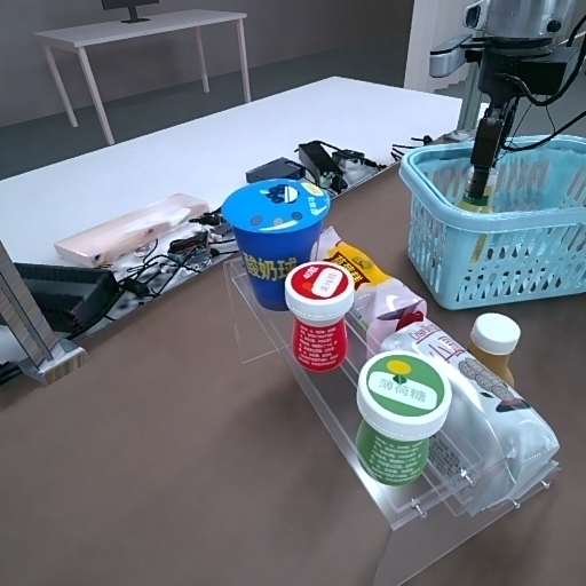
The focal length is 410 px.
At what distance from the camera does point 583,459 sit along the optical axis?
45.3 centimetres

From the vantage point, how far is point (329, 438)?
484mm

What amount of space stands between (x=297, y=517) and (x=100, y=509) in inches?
8.14

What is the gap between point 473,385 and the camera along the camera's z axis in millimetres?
323

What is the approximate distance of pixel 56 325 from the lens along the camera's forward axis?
640 millimetres

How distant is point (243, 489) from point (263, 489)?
0.022m

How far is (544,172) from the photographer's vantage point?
0.994 metres

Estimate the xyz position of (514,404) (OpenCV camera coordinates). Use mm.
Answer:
(168, 85, 313)

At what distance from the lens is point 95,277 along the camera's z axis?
68.5cm

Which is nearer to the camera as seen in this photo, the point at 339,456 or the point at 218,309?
the point at 339,456

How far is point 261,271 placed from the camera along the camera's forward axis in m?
0.386

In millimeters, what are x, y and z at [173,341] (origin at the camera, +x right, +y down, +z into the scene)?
(-178, 72, 615)

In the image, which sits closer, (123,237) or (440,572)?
(440,572)

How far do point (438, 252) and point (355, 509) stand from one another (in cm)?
36.3

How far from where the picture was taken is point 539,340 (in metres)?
0.587

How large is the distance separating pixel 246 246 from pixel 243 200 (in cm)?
4.1

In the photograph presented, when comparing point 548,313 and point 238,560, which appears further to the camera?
point 548,313
